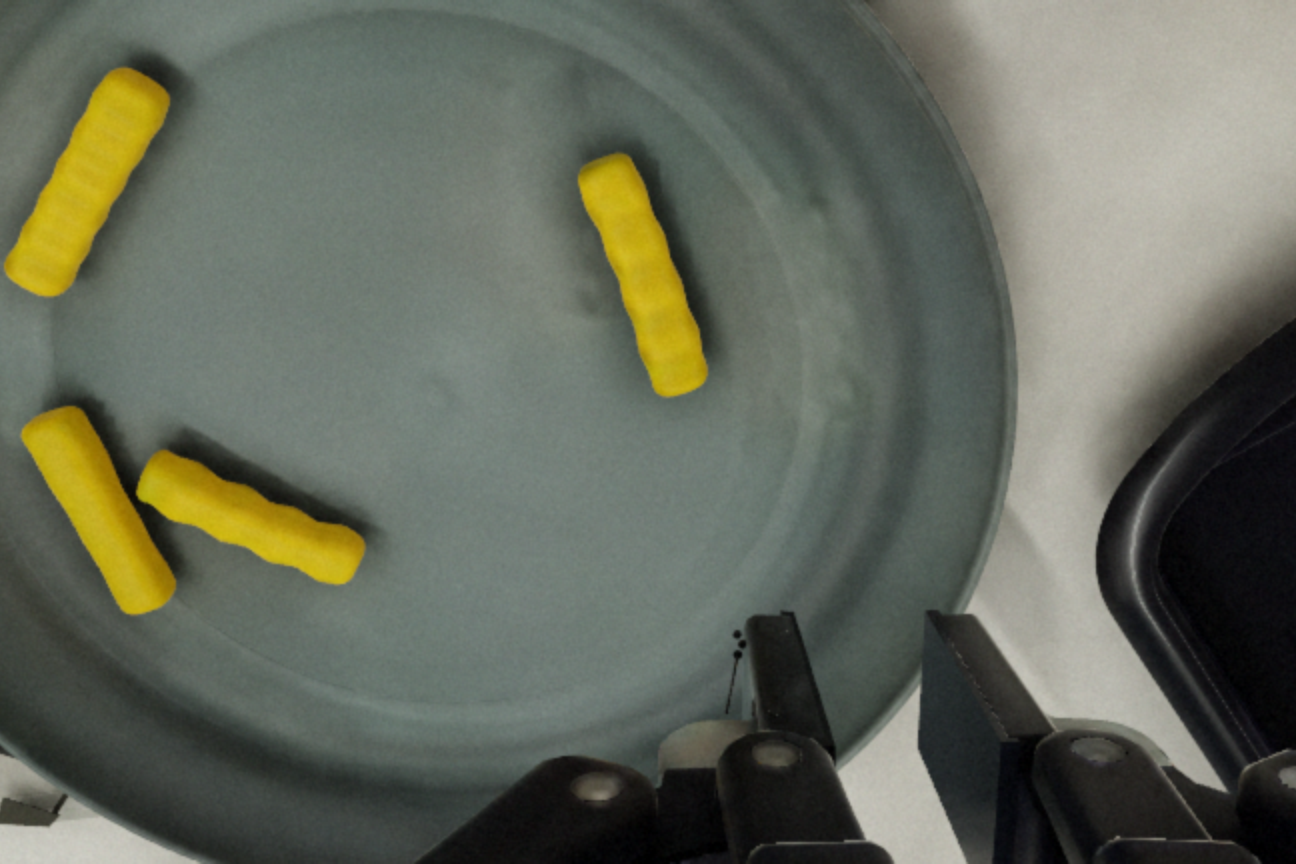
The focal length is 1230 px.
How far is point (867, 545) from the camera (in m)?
0.29
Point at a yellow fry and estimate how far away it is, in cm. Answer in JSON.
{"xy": [649, 291], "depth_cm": 25.9}
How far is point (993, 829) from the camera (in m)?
0.14
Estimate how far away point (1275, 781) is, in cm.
11.9
